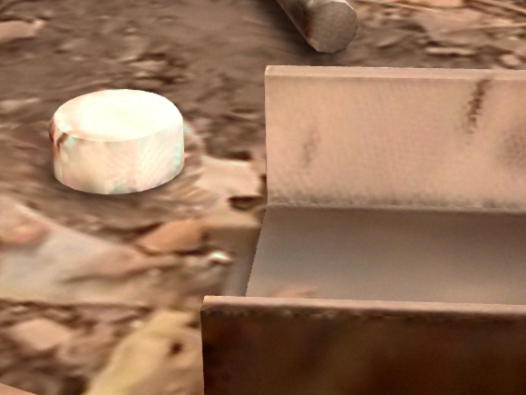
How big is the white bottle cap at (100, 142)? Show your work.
Actual size ≈ 3.5 cm
Opposite edges: (50, 146), (183, 137)
Apparent size = sqrt((183 - 50)^2 + (146 - 137)^2) = 133 px
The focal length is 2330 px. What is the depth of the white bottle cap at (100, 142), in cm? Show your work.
Distance = focal length * actual size / apparent size = 2330 * 3.5 / 133 = 61.3 cm
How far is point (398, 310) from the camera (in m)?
0.460
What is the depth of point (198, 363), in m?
0.523
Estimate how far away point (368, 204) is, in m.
0.575
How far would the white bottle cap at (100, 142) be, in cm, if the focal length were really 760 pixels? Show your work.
Distance = focal length * actual size / apparent size = 760 * 3.5 / 133 = 20.0 cm
